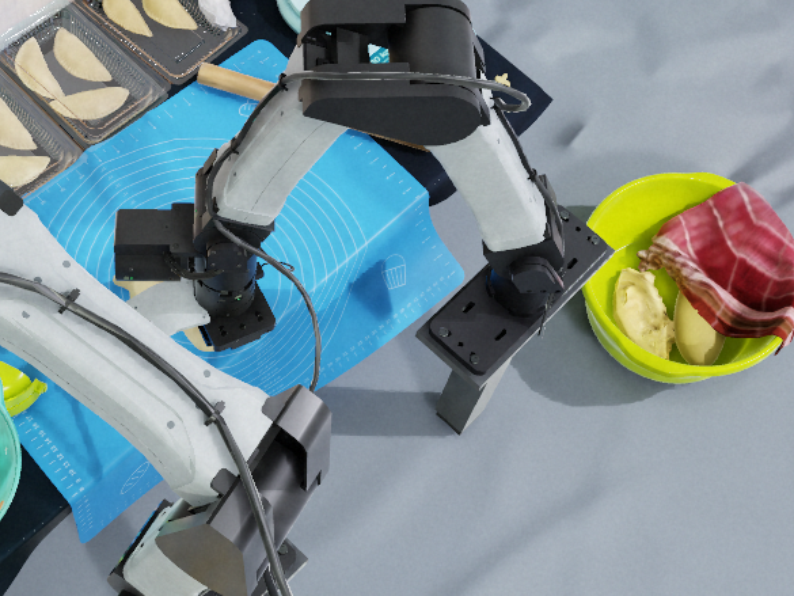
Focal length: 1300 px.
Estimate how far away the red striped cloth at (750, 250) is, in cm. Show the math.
True span ≈ 15.3 cm
Edges: (700, 314), (778, 216)
Span in the image = √((778 - 700)² + (314 - 216)²) = 125 px
Distance from the camera = focal length × true span / span in the image = 1300 × 15.3 / 125 = 159.1 cm
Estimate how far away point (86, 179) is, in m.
1.407
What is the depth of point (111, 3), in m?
1.507
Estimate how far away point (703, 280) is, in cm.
160.0
